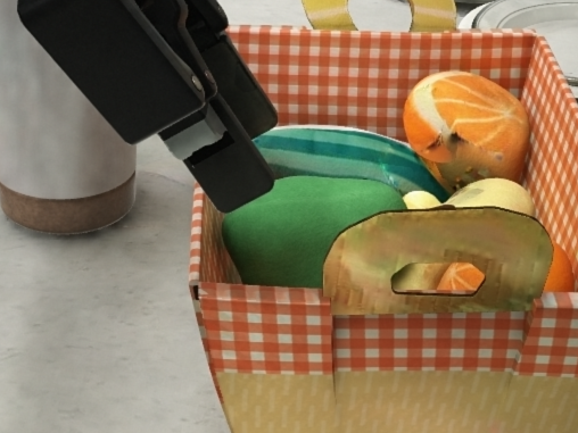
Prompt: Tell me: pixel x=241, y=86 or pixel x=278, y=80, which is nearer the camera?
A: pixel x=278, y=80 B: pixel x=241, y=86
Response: B

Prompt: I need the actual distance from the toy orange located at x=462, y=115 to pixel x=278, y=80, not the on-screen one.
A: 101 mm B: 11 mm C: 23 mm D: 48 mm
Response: A

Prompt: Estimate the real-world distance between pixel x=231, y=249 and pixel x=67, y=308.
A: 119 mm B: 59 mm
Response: A

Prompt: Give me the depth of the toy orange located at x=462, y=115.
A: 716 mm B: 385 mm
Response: A

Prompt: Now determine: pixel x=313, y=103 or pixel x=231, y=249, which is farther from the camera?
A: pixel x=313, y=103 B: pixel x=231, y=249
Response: A

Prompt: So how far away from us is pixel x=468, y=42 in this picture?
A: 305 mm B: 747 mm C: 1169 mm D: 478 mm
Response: B

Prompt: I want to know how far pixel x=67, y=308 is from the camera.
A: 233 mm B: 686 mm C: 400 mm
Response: B

